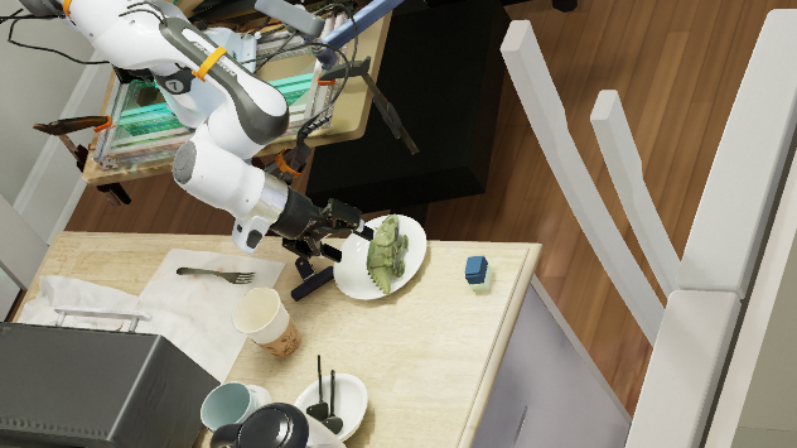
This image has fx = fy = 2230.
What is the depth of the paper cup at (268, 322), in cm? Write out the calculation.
Real size ≈ 12.9 cm
Opposite edges: (242, 296), (296, 350)
Size in pixels = sqrt((296 - 242)^2 + (350 - 296)^2) = 76 px
Distance = focal length * real size / size in pixels = 2230 * 12.9 / 76 = 378.5 cm
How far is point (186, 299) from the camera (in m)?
3.907
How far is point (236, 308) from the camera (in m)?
3.684
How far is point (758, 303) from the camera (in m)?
2.306
